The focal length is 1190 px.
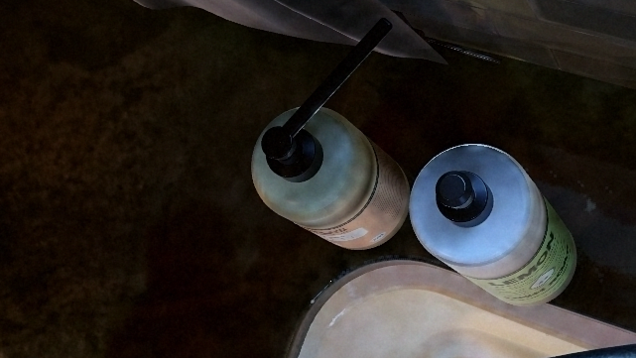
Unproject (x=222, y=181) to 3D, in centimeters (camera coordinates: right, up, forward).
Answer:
(-6.5, -0.2, 81.5)

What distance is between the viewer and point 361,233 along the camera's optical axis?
0.721 meters

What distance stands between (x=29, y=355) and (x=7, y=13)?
0.264 metres

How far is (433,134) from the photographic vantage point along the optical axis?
2.540ft

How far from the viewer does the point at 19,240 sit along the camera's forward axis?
857mm

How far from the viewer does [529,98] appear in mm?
759

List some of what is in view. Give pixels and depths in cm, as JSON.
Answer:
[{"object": "dish soap bottle", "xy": [528, 252], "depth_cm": 59.1}]

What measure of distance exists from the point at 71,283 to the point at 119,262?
4.0 cm

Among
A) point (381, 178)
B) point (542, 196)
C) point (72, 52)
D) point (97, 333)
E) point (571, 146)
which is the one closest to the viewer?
point (542, 196)

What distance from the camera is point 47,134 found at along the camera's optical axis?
869mm

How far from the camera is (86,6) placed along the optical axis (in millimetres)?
881

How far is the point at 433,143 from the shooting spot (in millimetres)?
773

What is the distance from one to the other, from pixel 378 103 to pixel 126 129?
18.7 cm

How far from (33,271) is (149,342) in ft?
0.357

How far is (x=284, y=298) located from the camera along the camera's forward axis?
2.568ft

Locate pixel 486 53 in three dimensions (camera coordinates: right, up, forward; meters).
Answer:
(0.108, 0.081, 0.774)

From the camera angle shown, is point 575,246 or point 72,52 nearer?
point 575,246

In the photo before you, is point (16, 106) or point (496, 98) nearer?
point (496, 98)
